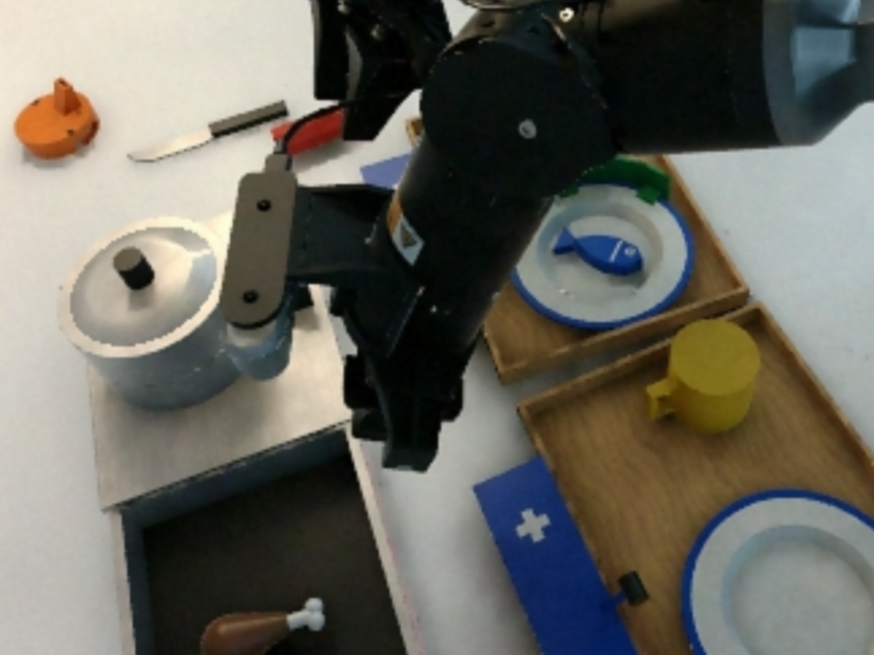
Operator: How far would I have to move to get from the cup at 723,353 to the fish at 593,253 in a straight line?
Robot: 124 mm.
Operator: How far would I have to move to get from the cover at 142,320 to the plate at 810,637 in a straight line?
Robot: 381 mm.
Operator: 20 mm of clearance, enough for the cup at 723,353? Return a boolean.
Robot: False
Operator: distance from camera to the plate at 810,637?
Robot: 470 mm.
